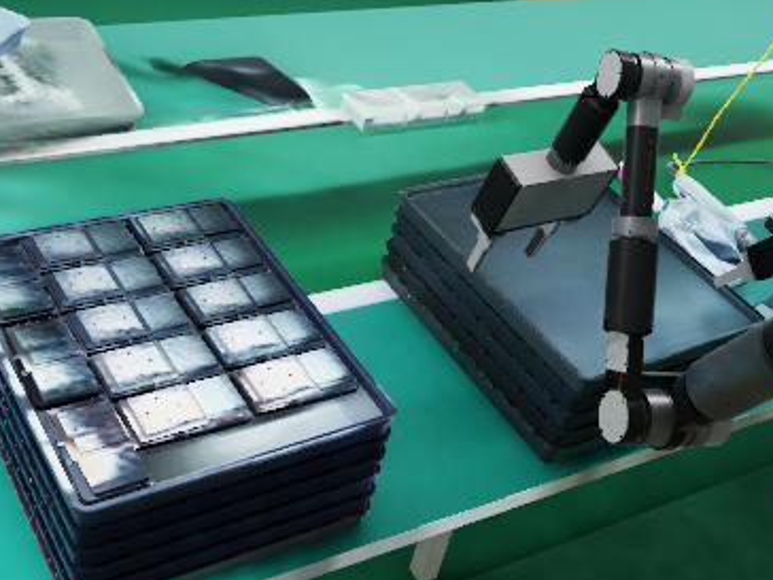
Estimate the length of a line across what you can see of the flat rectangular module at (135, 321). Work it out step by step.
Real span ≈ 11.6 cm
Edge pixels: (74, 335), (182, 311)
Apparent span = √((182 - 74)² + (335 - 311)²) = 111 px
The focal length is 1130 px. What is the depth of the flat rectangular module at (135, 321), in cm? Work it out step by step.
Depth = focal length · real span / apparent span = 1130 · 11.6 / 111 = 118.1 cm
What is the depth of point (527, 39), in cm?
239.5
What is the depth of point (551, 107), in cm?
218.3
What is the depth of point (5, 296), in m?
1.18
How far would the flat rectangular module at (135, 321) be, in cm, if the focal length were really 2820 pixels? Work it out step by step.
Depth = focal length · real span / apparent span = 2820 · 11.6 / 111 = 294.7 cm
